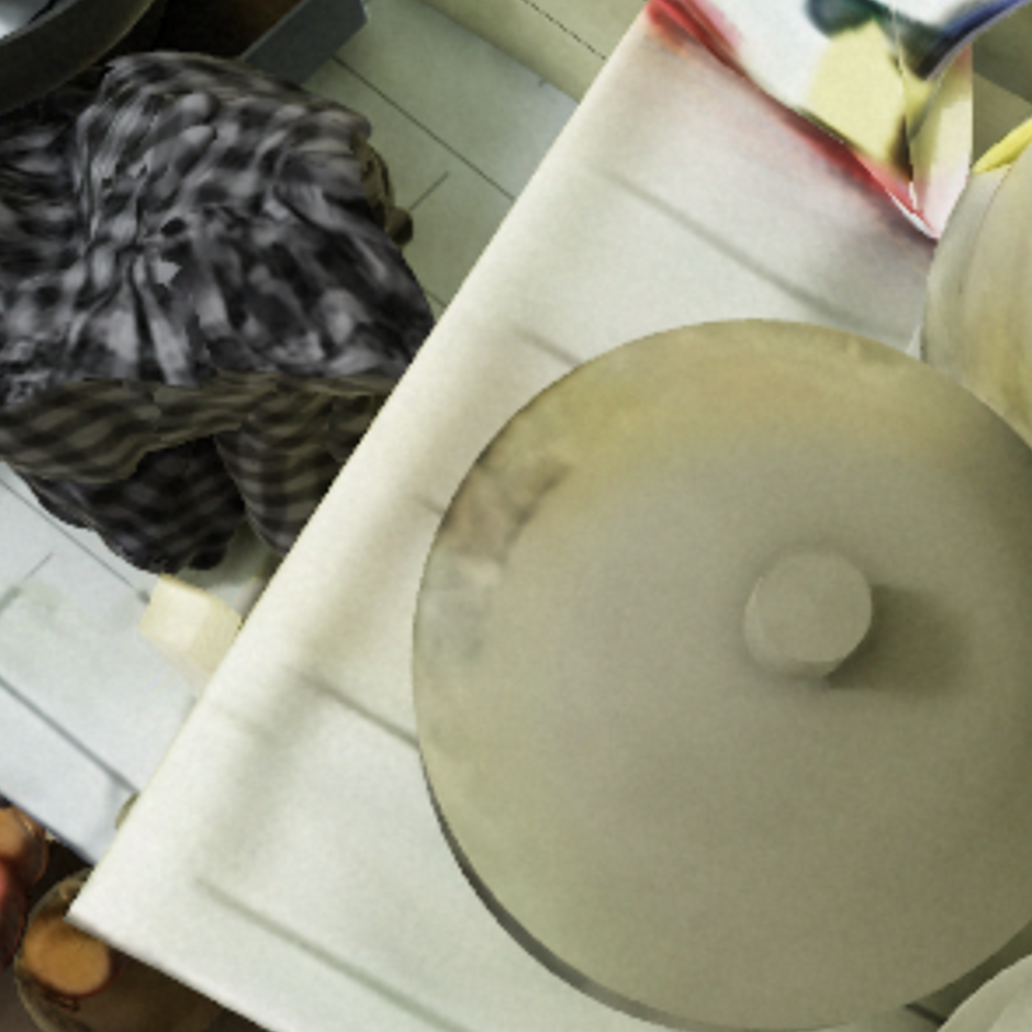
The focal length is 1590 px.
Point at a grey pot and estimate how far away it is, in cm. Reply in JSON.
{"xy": [645, 683], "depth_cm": 39.0}
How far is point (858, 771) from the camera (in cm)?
39.4
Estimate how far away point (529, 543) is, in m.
0.403
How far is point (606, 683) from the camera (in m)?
0.390
